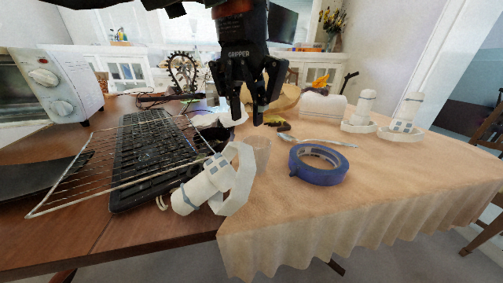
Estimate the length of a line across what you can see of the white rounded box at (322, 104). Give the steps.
True size ≈ 11.2 cm
Edges: (320, 122), (325, 88)
Size in pixels = √((325 - 320)² + (122 - 88)²) = 34 px
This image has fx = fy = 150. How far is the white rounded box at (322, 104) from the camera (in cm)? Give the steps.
Depth = focal length · true size / size in pixels = 150 · 11.2 / 34 = 49.4 cm
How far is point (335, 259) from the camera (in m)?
0.828
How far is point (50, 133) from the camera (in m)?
0.413
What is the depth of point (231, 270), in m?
0.232
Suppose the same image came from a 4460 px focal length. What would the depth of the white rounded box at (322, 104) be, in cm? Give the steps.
Depth = focal length · true size / size in pixels = 4460 · 11.2 / 34 = 1469.2 cm
